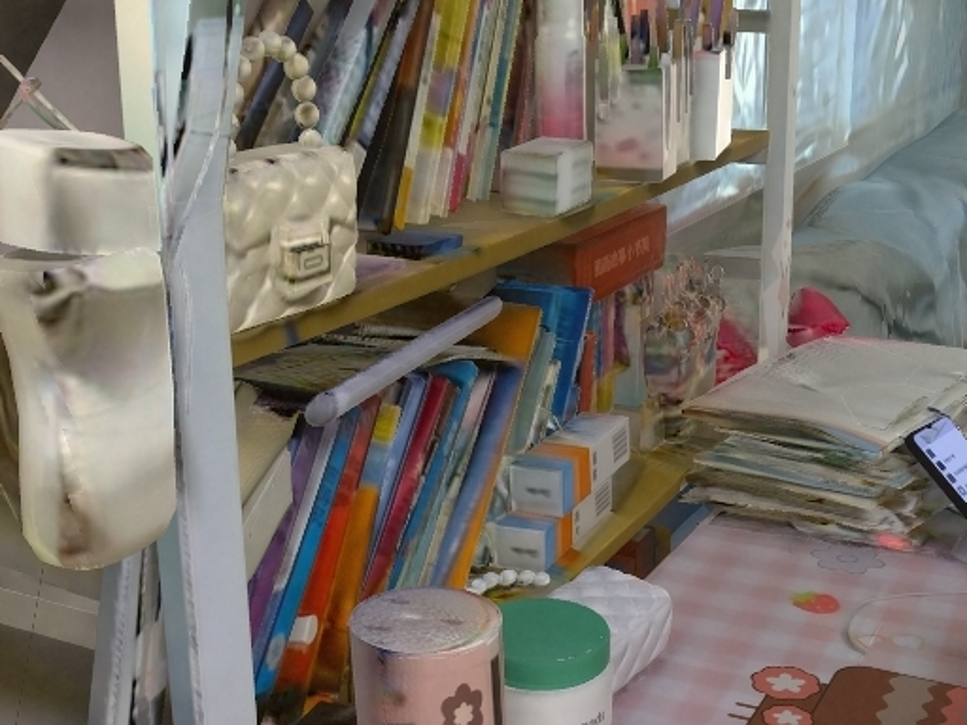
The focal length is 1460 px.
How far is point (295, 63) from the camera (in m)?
0.74
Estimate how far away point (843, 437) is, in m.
1.22
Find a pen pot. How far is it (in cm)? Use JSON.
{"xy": [682, 89], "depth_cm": 121.1}
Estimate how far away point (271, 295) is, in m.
0.72
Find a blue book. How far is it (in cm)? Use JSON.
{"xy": [276, 629], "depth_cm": 89.4}
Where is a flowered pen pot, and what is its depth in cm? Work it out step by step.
Position in the image: (650, 118)
Edge pixels: (595, 91), (675, 91)
Size in pixels = 675 − 595 = 80 px
Actual size ≈ 6.4 cm
Depth = focal length × actual size ÷ size in pixels = 1460 × 6.4 ÷ 80 = 116.8 cm
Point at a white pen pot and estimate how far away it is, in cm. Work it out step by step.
Position in the image: (703, 125)
Edge pixels: (708, 22), (708, 160)
Size in pixels = 160 − 22 = 138 px
Actual size ≈ 11.5 cm
Depth = focal length × actual size ÷ size in pixels = 1460 × 11.5 ÷ 138 = 121.7 cm
